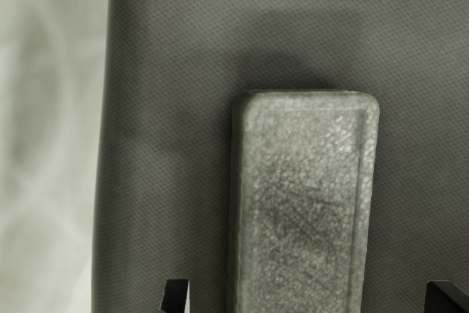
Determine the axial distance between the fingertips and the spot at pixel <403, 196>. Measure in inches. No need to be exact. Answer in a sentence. Looking down the gripper's axis, the fingertips are behind the spot at pixel <403, 196> by 2 inches.
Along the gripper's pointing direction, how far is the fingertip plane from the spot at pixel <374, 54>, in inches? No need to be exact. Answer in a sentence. Moving straight along its axis, the tool tip reaches the level of the spot at pixel <374, 54> after 2 inches.
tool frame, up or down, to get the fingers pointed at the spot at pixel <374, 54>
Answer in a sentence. In the gripper's frame, pointing straight at the spot at pixel <374, 54> requires the gripper to move up.
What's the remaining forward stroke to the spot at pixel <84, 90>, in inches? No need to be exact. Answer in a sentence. The remaining forward travel before the fingers are even with the spot at pixel <84, 90> is 11 inches.
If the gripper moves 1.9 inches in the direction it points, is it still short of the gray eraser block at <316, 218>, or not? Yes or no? no
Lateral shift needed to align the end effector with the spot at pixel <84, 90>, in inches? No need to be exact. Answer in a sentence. The lateral offset of the spot at pixel <84, 90> from the gripper fingertips is 6 inches to the left.
